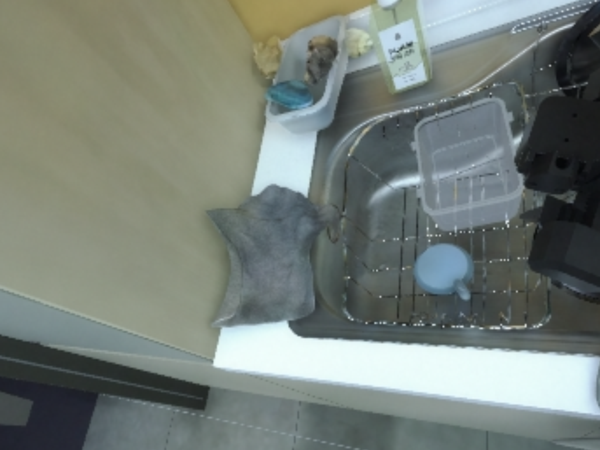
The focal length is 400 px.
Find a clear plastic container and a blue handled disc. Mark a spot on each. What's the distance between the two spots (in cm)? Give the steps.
Clear plastic container: at (487, 212), depth ≈ 55.8 cm
Blue handled disc: at (441, 261), depth ≈ 60.1 cm
Offset across the image ≈ 7.9 cm
Depth offset = 60.1 − 55.8 = 4.3 cm
Total distance = √(offset across the image² + depth offset²) = √(7.9² + 4.3²) = 9.0 cm
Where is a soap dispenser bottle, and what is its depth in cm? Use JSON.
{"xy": [399, 14], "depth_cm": 53.6}
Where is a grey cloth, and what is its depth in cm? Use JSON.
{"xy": [277, 253], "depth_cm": 64.7}
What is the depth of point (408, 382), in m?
0.486
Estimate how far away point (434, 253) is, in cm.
61.1
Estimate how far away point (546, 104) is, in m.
0.300
